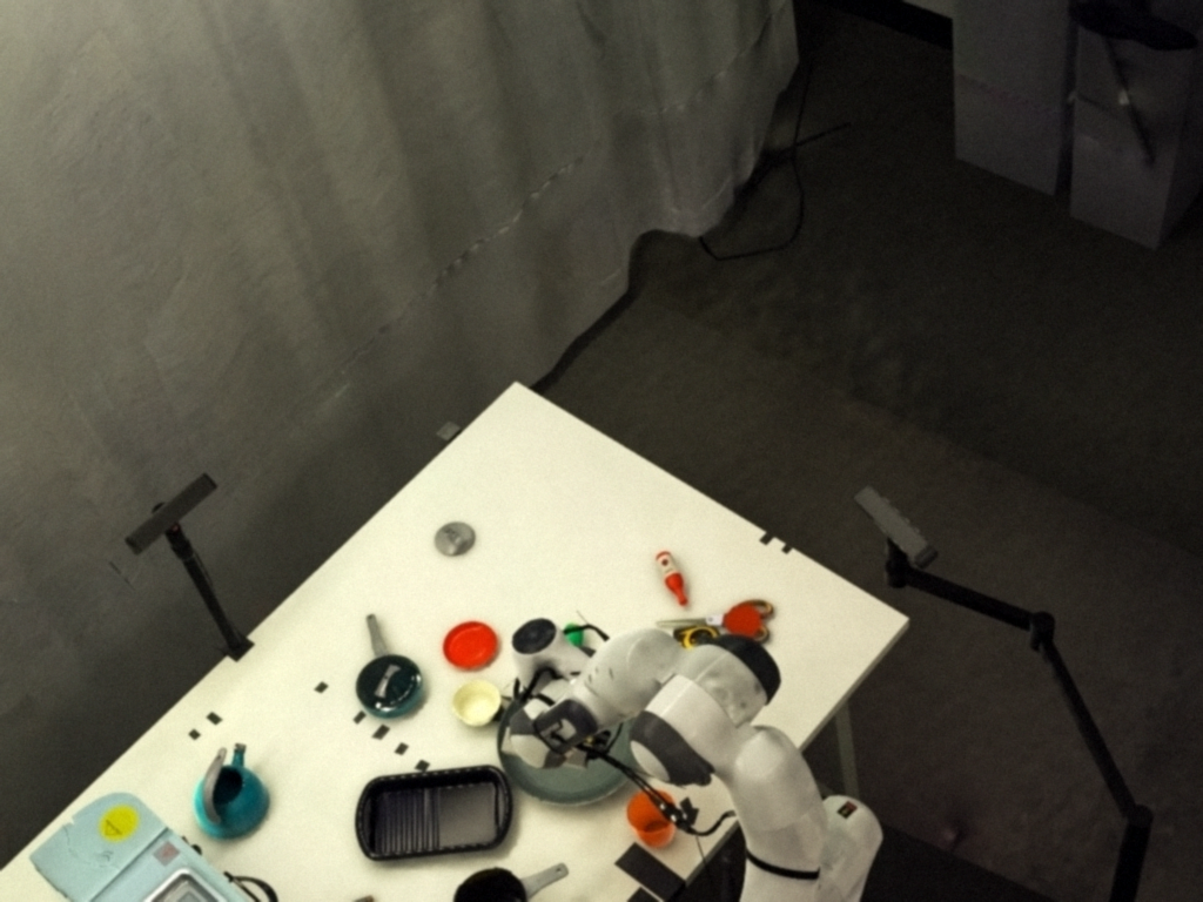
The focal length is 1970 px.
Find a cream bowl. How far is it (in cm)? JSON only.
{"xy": [471, 697], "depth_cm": 334.8}
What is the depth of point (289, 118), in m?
3.626
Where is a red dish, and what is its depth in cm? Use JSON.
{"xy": [466, 641], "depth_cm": 342.3}
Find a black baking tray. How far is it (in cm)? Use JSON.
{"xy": [394, 814], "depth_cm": 323.3}
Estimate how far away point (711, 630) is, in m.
3.309
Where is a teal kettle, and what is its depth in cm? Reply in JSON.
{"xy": [227, 807], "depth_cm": 320.5}
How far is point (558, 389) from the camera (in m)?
4.761
